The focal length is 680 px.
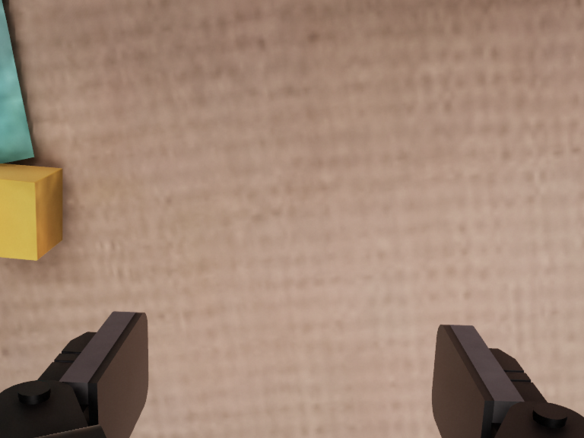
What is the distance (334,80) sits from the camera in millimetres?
308

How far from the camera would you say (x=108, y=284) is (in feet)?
1.089

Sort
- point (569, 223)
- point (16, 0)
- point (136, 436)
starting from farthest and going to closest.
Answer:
point (136, 436)
point (569, 223)
point (16, 0)

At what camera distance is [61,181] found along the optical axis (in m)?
0.317

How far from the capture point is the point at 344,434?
1.146 feet

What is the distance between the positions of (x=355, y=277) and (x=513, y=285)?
7.6 centimetres

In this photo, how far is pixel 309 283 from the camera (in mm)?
331

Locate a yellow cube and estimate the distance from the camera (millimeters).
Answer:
[6,227], 288 millimeters

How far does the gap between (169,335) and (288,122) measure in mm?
121

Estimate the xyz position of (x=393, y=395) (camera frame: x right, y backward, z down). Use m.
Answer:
(0.051, -0.344, 0.089)

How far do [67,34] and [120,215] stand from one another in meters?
0.086

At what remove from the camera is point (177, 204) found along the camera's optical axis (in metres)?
0.322

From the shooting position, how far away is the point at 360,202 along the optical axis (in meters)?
0.321

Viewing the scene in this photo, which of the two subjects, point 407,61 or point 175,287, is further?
point 175,287

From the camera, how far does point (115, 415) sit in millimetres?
127

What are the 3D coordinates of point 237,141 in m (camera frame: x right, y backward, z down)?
(-0.025, -0.315, -0.036)

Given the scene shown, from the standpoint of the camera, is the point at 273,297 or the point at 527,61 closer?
the point at 527,61

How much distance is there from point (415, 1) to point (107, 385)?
235mm
